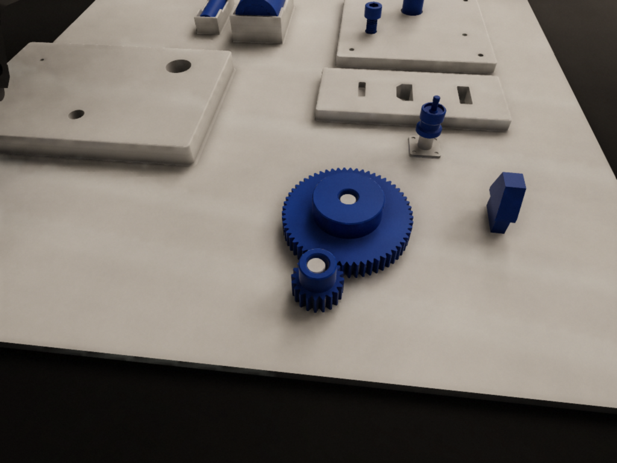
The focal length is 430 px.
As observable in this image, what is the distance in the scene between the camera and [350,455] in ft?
0.497

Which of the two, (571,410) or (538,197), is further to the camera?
(538,197)

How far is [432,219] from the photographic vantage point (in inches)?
8.39

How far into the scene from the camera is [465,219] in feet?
0.699

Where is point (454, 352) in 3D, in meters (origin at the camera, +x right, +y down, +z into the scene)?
(0.058, 0.048, 0.169)

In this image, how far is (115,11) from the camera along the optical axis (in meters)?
0.369

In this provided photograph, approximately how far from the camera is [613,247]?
0.201 metres

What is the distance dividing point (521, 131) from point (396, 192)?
10.5cm

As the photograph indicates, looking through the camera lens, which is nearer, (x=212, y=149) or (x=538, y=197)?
(x=538, y=197)

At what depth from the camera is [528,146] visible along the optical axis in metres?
0.248

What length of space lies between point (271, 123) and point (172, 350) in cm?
15.2

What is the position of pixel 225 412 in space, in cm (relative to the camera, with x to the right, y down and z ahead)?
(-3.2, 6.8, 16.1)

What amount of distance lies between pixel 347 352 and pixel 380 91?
0.173 metres

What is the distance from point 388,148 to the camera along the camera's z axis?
0.815 ft

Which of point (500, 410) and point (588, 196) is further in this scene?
point (588, 196)

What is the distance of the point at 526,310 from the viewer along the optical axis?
0.180 meters

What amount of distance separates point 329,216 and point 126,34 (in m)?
0.267

